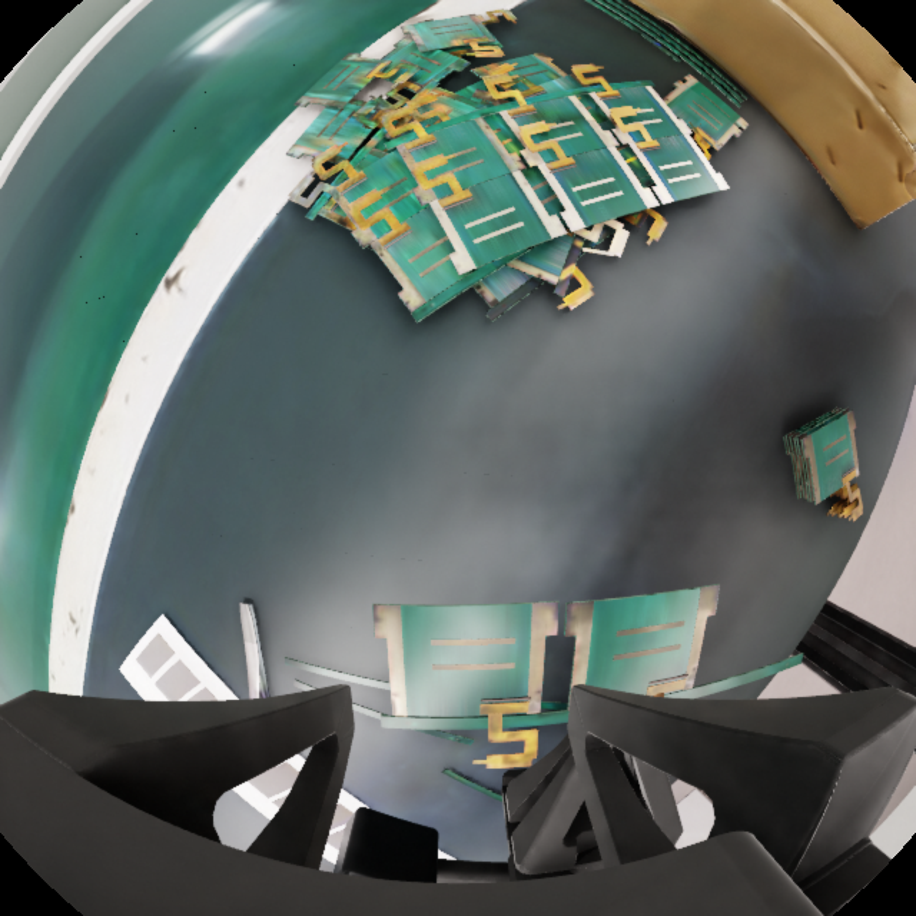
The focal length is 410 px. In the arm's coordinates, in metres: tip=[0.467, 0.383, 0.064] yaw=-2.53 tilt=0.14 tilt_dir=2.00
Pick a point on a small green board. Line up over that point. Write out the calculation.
Small green board: at (483, 673)
Where the gripper would land: (462, 665)
Error right in the picture ~ 0.006 m
Error up in the picture ~ -0.003 m
Picture right, in the arm's axes = (cos(yaw), sin(yaw)) = (cos(-2.53), sin(-2.53)) = (-0.819, -0.574)
Picture up, in the arm's axes = (-sin(yaw), cos(yaw)) = (0.574, -0.819)
Move = error right * picture right + error up * picture up = 0.006 * (-0.819, -0.574) + (-0.003) * (0.574, -0.819) = (-0.007, -0.001) m
Target = tip + move = (0.467, 0.383) + (-0.007, -0.001) = (0.460, 0.382) m
Length of the move = sqrt((-0.007)**2 + (-0.001)**2) = 0.007 m
Already lined up (within 0.02 m)? 0.007 < 0.02, so yes
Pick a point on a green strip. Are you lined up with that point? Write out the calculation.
Green strip: at (677, 694)
Where the gripper would land: (462, 665)
Error right in the picture ~ 0.074 m
Error up in the picture ~ -0.020 m
Picture right, in the arm's axes = (cos(yaw), sin(yaw)) = (cos(-2.53), sin(-2.53)) = (-0.819, -0.574)
Picture up, in the arm's axes = (-sin(yaw), cos(yaw)) = (0.574, -0.819)
Move = error right * picture right + error up * picture up = 0.074 * (-0.819, -0.574) + (-0.020) * (0.574, -0.819) = (-0.072, -0.026) m
Target = tip + move = (0.467, 0.383) + (-0.072, -0.026) = (0.395, 0.357) m
Length of the move = sqrt((-0.072)**2 + (-0.026)**2) = 0.077 m
Lined up (within 0.02 m)? 0.077 >= 0.02, so no
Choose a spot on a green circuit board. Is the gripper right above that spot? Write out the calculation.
Green circuit board: at (515, 219)
Where the gripper would land: (462, 665)
Error right in the picture ~ 0.023 m
Error up in the picture ~ 0.161 m
Picture right, in the arm's axes = (cos(yaw), sin(yaw)) = (cos(-2.53), sin(-2.53)) = (-0.819, -0.574)
Picture up, in the arm's axes = (-sin(yaw), cos(yaw)) = (0.574, -0.819)
Move = error right * picture right + error up * picture up = 0.023 * (-0.819, -0.574) + 0.161 * (0.574, -0.819) = (0.074, -0.145) m
Target = tip + move = (0.467, 0.383) + (0.074, -0.145) = (0.541, 0.238) m
Length of the move = sqrt(0.074**2 + (-0.145)**2) = 0.163 m
Lined up (within 0.02 m)? 0.163 >= 0.02, so no
